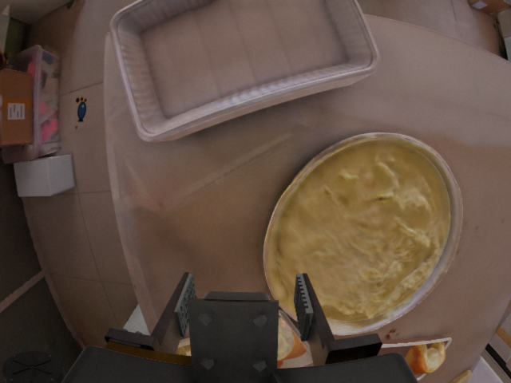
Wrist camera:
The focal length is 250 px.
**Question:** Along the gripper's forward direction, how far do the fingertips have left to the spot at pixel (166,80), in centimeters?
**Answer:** 8.3 cm

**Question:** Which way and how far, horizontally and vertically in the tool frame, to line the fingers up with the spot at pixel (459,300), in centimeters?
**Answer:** right: 38.9 cm; down: 17.8 cm

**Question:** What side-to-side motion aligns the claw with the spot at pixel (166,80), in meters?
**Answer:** left: 0.073 m

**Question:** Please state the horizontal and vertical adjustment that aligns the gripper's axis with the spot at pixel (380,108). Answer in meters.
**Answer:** right: 0.152 m; up: 0.130 m

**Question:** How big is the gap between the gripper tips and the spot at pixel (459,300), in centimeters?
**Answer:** 44.3 cm

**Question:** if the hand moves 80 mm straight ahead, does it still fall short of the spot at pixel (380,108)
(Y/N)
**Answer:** Y

